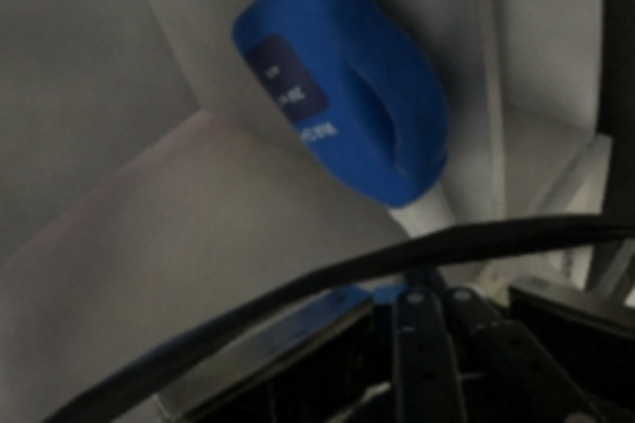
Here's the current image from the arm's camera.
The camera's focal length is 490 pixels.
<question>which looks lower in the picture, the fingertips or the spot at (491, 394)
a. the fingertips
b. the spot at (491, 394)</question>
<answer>b</answer>
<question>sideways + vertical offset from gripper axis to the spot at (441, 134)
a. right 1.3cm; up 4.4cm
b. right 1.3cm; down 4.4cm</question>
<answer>a</answer>
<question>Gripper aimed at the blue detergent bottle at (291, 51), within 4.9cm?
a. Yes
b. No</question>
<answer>b</answer>
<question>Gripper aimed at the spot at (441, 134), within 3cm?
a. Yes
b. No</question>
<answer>b</answer>
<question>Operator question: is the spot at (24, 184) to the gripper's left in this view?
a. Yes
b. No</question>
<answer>a</answer>
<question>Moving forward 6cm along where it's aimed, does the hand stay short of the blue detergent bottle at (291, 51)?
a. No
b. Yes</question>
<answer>a</answer>
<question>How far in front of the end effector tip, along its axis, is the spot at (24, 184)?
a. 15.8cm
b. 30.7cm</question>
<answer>a</answer>
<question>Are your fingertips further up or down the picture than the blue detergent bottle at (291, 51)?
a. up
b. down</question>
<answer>b</answer>
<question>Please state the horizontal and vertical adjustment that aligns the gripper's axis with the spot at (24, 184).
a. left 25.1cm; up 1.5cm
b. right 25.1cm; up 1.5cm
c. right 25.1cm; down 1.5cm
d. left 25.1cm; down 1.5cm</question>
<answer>d</answer>
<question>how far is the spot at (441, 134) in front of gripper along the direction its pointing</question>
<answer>1.8cm.</answer>
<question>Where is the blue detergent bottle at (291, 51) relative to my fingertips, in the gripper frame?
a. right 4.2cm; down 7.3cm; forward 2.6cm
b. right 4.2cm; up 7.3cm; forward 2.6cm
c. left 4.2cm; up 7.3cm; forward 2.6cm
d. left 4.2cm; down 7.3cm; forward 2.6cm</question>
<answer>c</answer>
